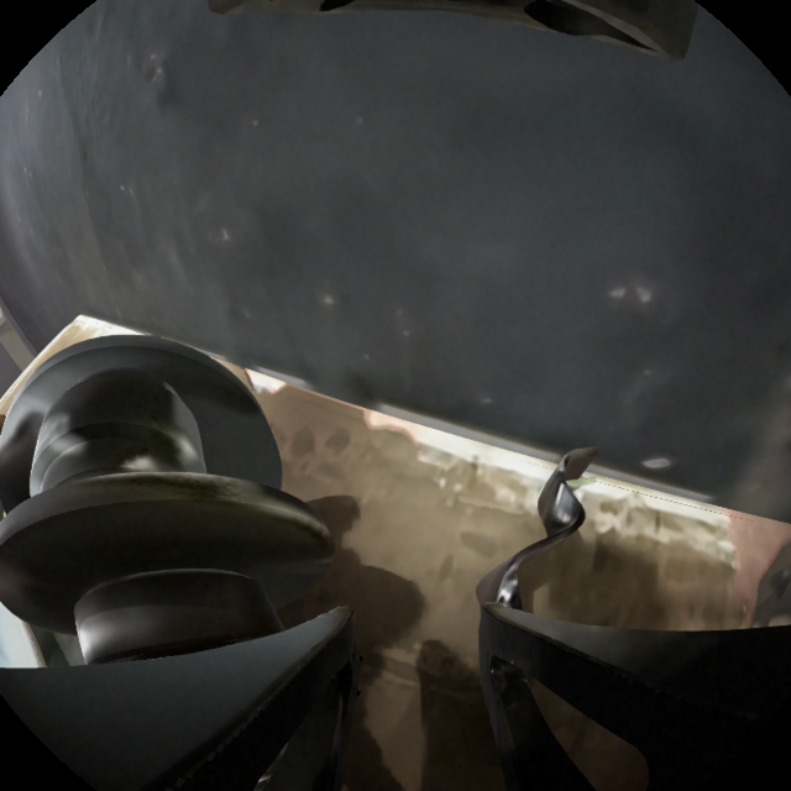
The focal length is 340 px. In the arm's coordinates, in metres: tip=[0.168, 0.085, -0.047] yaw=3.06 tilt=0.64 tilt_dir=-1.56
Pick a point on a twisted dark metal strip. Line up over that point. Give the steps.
Twisted dark metal strip: pixel (564, 513)
Spot straight below the gripper: (419, 634)
Offset right in the image ≈ 0.054 m
Offset up in the image ≈ 0.038 m
Image right, in the arm's axes = (cos(yaw), sin(yaw)) = (cos(3.06), sin(3.06)) = (-0.997, 0.082)
Image up, in the arm's axes = (-sin(yaw), cos(yaw)) = (-0.082, -0.997)
Move = offset right × image right + offset up × image up = 0.054 × (-0.997, 0.082) + 0.038 × (-0.082, -0.997) = (-0.057, -0.033) m
Target = tip + move = (0.168, 0.085) + (-0.057, -0.033) = (0.111, 0.052) m
Distance to move = √((-0.057)² + (-0.033)²) = 0.066 m
Lined up already (within 0.02 m)? 0.066 ≥ 0.02, so no
